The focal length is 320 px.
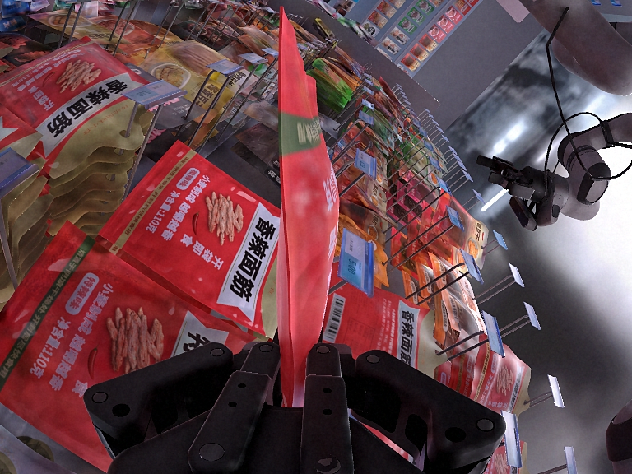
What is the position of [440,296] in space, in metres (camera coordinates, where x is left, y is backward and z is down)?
(-0.323, -0.764, 0.155)

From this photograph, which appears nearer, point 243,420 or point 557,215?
point 243,420

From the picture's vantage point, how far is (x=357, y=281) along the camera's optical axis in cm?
31.2

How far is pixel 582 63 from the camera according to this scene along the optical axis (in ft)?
1.117

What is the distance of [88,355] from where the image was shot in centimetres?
18.8

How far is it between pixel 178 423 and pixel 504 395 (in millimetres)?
632

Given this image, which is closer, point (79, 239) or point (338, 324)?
point (79, 239)

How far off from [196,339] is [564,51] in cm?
75.1

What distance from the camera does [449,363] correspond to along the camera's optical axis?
1.986 feet

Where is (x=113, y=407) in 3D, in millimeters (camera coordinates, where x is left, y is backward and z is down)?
(59, -70, 50)

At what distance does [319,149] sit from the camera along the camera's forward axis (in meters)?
0.106

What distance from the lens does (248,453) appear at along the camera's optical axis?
0.064 m

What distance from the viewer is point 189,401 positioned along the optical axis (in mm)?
103

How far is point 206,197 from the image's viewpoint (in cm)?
34.7

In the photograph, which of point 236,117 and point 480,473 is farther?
point 236,117

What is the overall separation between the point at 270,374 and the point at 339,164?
101.3 cm

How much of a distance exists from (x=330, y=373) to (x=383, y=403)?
0.034 metres
